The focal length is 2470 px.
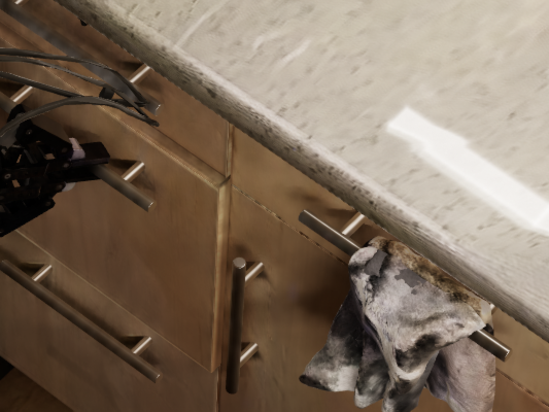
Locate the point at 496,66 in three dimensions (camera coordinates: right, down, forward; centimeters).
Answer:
(17.5, -11.0, 194.0)

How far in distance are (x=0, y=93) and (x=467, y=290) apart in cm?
49.3

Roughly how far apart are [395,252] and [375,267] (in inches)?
0.75

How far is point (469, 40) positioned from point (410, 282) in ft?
0.665

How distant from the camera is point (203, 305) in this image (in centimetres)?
222.2

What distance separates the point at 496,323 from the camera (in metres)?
1.925

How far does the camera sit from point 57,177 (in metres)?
2.111

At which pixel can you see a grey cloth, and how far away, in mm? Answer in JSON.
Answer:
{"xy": [429, 344], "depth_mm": 1885}

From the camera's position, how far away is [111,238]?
2.258m

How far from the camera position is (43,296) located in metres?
2.390

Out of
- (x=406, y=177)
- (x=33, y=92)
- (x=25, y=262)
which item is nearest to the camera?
(x=406, y=177)

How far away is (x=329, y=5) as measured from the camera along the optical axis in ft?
6.455

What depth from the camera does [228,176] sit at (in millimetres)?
2071

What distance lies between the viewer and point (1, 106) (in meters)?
2.155

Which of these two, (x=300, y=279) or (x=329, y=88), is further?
(x=300, y=279)

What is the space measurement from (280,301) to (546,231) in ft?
1.169

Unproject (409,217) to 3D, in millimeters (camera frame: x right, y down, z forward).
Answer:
(102, 9, 1856)

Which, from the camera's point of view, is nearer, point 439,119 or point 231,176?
point 439,119
